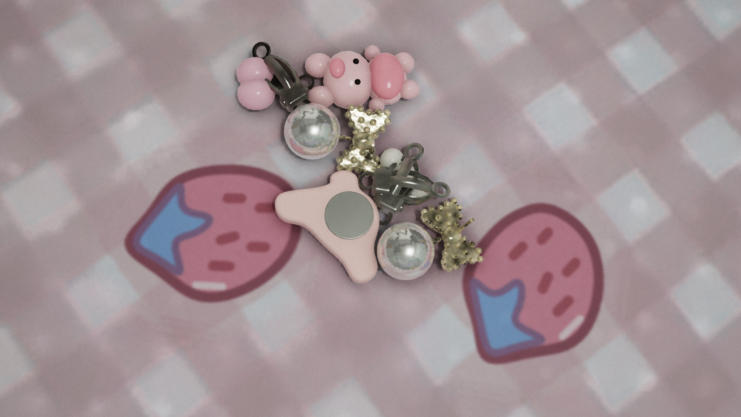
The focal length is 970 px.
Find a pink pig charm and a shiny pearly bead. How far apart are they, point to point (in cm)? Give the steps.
Pink pig charm: pixel (341, 72), depth ≈ 20.1 cm
Shiny pearly bead: pixel (408, 257), depth ≈ 18.9 cm
Offset in the image plane ≈ 4.0 cm
Depth offset = 20.1 − 18.9 = 1.2 cm
Total distance = √(offset in the image plane² + depth offset²) = √(4.0² + 1.2²) = 4.2 cm
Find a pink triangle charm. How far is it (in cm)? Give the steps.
Position in the image: (326, 205)
Edge pixels: (320, 242), (412, 143)
Size in pixels = √((412 − 320)² + (242 − 143)²) = 135 px
Physical size ≈ 2.9 cm
Depth = focal length × physical size ÷ size in pixels = 970 × 2.9 ÷ 135 = 20.8 cm
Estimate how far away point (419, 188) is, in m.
0.198
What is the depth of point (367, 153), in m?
0.202
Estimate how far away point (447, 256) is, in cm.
19.7
